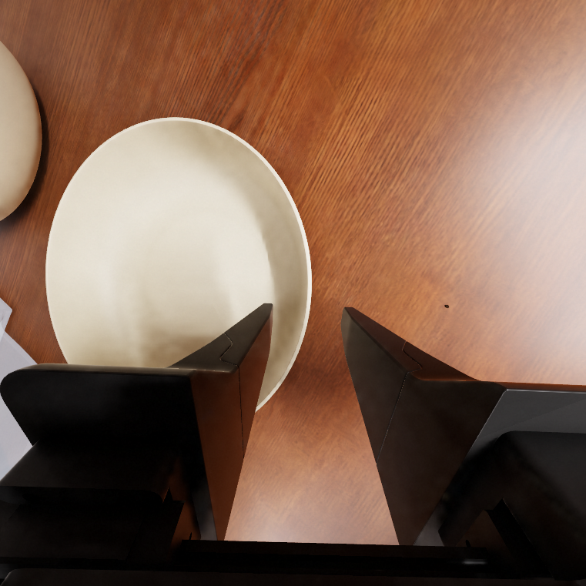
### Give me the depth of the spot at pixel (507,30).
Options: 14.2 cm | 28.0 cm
14.2 cm

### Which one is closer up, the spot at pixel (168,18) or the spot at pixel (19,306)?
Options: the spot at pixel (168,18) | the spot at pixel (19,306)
the spot at pixel (168,18)

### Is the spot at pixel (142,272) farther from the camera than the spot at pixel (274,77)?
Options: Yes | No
Yes

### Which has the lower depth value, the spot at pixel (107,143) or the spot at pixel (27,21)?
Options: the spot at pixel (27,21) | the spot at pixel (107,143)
the spot at pixel (107,143)

